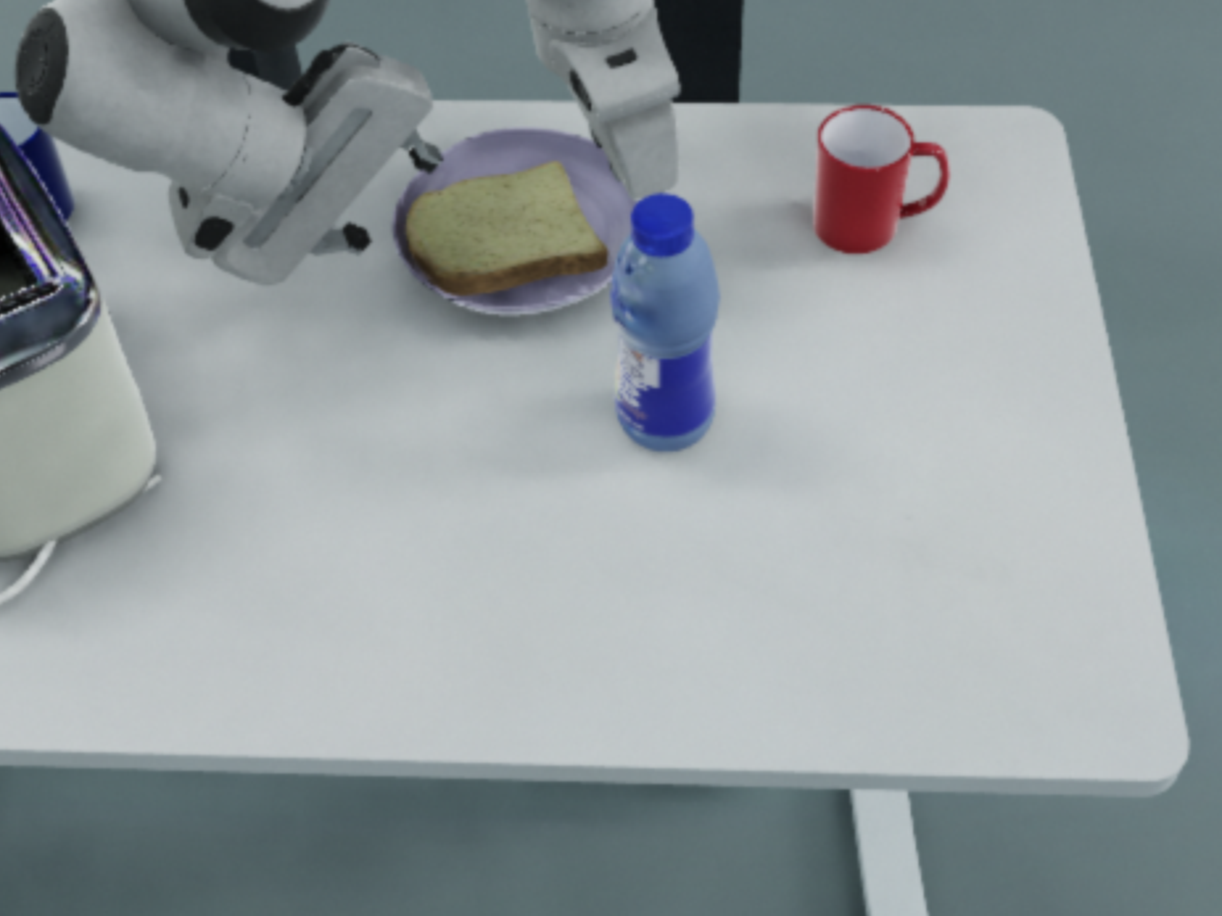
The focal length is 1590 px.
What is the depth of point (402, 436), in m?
1.148
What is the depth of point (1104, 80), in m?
2.373
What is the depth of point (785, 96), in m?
2.364
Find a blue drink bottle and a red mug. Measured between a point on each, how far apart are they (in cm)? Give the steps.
Blue drink bottle: at (682, 413), depth ≈ 109.5 cm
Red mug: at (861, 141), depth ≈ 124.9 cm
Gap in the image plane ≈ 25.1 cm
Depth gap = 124.9 - 109.5 = 15.4 cm
Distance = √(gap in the image plane² + depth gap²) = √(25.1² + 15.4²) = 29.4 cm
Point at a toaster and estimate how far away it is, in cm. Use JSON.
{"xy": [64, 450], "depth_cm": 102.5}
